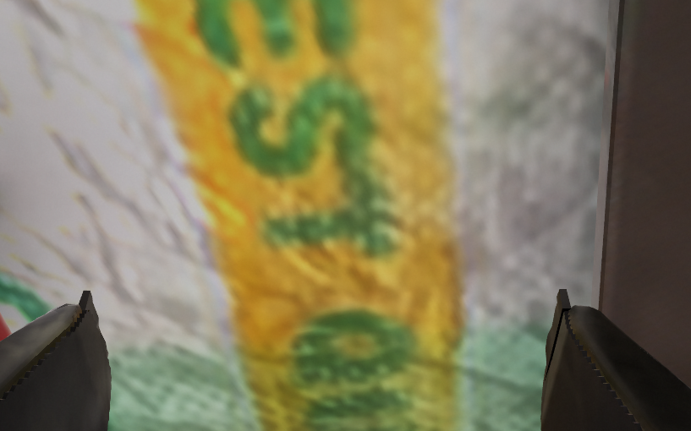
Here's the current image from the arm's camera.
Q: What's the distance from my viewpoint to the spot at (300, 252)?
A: 5.0 in
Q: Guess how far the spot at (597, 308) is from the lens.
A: 4.9 in
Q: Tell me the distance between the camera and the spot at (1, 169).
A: 4.6 in
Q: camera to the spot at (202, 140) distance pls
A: 4.4 in
